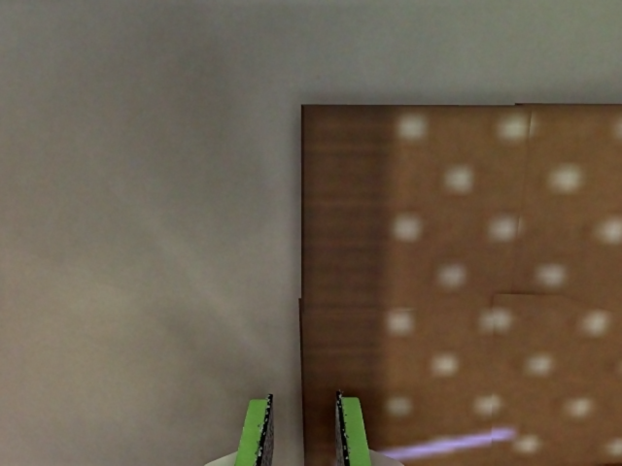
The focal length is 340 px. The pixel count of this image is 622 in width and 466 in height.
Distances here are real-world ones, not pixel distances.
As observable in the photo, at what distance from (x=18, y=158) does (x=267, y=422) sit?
0.432 feet

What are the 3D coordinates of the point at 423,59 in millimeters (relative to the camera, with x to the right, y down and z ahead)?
(40, -61, 121)

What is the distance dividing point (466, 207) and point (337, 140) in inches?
2.09

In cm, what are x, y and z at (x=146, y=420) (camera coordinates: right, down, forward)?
(-7.0, 8.0, 14.6)

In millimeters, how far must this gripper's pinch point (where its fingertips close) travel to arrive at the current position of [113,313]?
87

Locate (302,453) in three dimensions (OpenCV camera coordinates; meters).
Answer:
(-0.004, 0.096, 0.149)

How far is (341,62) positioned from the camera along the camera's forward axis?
0.121 metres

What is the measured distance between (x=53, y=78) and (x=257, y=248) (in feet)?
0.308

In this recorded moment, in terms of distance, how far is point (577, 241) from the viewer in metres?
0.125

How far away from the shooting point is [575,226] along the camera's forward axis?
0.409ft

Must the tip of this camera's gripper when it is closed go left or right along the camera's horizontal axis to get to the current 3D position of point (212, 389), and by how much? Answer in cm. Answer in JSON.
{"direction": "left", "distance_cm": 3.9}

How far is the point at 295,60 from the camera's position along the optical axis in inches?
4.77

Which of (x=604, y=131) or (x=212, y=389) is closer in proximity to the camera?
(x=604, y=131)

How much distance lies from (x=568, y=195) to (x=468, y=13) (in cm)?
7.3

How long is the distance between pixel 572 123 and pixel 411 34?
64mm

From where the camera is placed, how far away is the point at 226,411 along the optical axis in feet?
0.475

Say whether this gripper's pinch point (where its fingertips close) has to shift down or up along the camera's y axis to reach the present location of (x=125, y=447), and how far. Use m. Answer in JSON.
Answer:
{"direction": "down", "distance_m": 0.019}

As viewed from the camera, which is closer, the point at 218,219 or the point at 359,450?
the point at 359,450

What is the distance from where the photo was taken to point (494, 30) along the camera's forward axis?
120 mm

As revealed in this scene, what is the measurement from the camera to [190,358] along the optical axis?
0.141m

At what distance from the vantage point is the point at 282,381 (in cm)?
14.3

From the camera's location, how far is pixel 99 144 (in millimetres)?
126

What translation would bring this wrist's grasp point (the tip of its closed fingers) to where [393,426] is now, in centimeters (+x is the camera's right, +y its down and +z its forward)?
(3.6, 0.6, 0.5)

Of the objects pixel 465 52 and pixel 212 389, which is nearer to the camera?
pixel 465 52

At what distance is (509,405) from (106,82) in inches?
7.72
